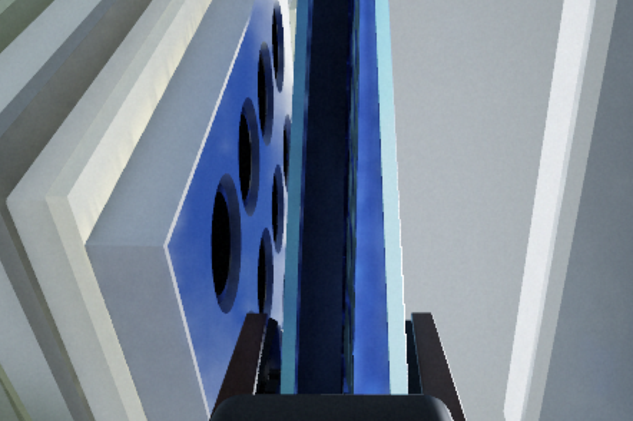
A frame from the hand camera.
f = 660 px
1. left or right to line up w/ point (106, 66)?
Left!
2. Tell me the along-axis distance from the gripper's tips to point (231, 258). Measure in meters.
0.110 m ahead.
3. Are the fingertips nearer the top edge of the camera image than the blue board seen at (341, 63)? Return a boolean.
False.
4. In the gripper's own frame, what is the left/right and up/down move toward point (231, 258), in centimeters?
Shift 4.3 cm left and 4.1 cm down.
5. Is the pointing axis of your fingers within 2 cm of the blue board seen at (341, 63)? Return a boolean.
False
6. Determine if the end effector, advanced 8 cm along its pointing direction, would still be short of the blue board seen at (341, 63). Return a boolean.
False
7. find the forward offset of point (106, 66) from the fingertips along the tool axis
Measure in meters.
Point (106, 66) is 0.124 m ahead.
